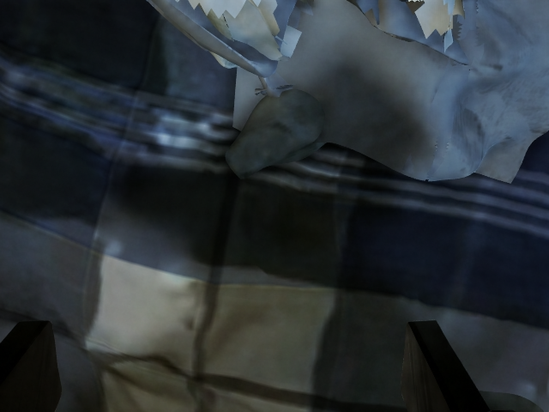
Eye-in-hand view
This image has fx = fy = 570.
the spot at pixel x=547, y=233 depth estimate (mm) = 380
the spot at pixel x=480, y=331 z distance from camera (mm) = 375
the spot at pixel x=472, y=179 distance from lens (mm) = 376
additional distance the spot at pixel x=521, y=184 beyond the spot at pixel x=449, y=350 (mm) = 252
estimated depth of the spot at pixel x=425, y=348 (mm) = 125
